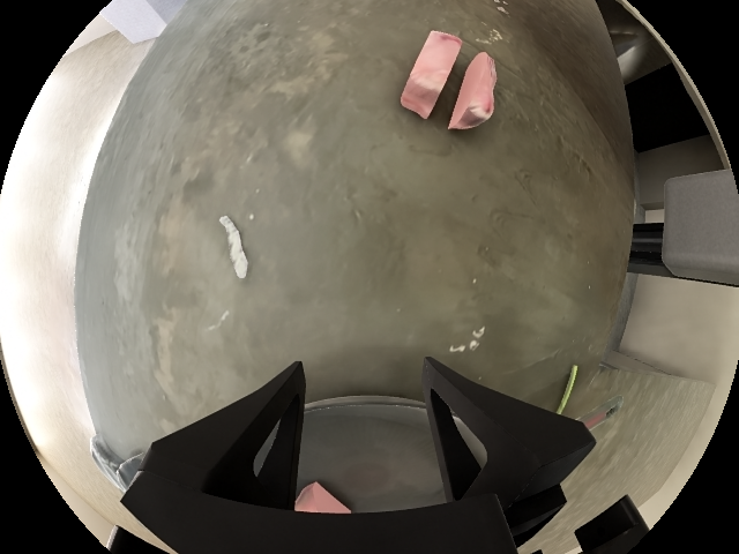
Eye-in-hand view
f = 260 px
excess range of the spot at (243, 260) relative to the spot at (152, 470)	16.9 cm.
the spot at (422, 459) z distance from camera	21.8 cm.
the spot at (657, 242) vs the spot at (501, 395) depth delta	24.4 cm.
